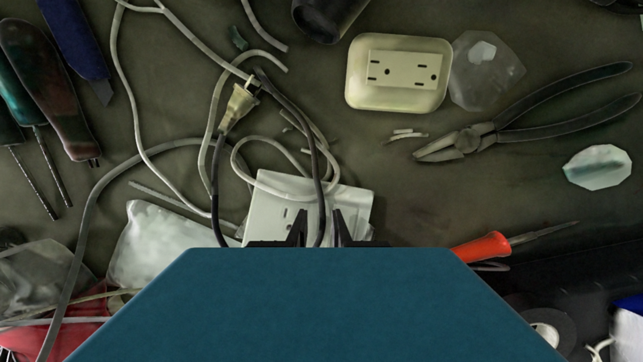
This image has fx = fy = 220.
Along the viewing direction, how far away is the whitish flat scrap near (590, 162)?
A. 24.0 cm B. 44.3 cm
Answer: A
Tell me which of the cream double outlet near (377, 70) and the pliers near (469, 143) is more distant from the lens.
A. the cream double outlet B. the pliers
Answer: B
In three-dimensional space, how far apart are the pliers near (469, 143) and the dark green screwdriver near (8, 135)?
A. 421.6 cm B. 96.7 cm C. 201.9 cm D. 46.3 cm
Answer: D
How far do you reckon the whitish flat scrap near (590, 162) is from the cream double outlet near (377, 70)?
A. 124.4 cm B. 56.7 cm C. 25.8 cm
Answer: C
